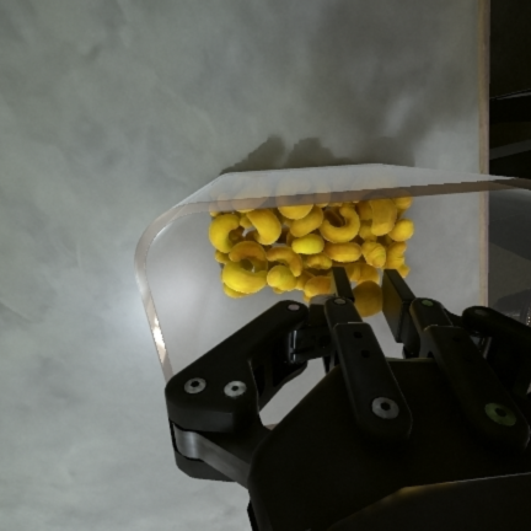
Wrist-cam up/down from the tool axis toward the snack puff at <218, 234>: Up.
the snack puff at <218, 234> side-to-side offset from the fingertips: Left 90 mm.
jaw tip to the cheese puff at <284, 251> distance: 73 mm.
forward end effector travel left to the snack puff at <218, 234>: 49 mm.
